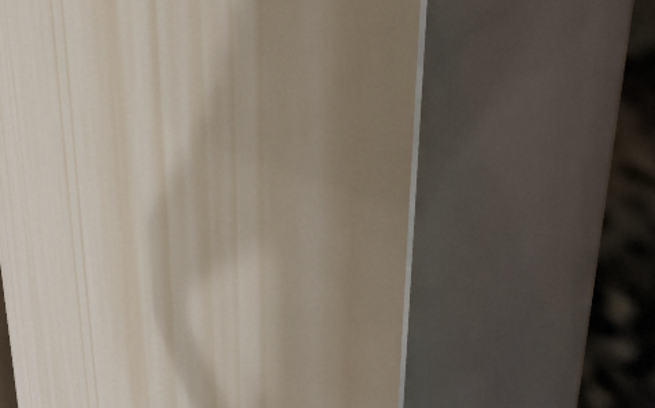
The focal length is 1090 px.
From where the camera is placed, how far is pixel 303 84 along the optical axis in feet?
0.271

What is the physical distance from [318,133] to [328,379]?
0.021m

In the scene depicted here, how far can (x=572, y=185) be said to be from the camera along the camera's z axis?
3.02 inches

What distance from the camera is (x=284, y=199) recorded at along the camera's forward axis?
9.0cm

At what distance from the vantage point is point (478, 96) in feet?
0.229

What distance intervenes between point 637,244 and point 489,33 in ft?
0.376

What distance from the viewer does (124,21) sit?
0.124m

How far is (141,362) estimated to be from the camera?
0.478 ft

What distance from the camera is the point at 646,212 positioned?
0.172m

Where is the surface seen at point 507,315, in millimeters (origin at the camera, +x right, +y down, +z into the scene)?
(13, 8, 79)

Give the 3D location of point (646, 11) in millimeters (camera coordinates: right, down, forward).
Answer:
(46, -28, 161)

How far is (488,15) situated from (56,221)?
0.130 m

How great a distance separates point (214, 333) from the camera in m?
0.114

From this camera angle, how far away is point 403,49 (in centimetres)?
6.8

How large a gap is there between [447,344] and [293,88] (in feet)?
0.075

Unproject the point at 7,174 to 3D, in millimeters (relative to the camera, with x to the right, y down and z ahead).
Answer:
(-67, -6, 225)

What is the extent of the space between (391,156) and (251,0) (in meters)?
0.024
